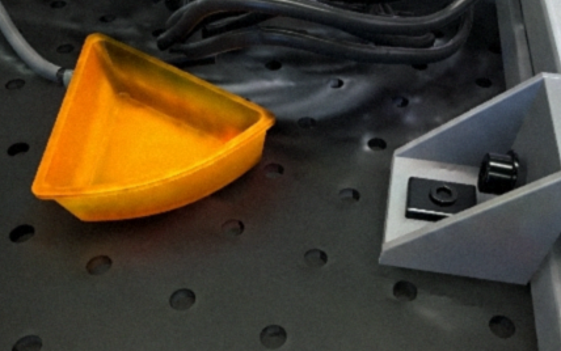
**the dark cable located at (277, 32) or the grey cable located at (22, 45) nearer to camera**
It's the dark cable.

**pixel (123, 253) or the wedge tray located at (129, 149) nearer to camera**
It's pixel (123, 253).

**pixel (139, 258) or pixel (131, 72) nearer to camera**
It's pixel (139, 258).

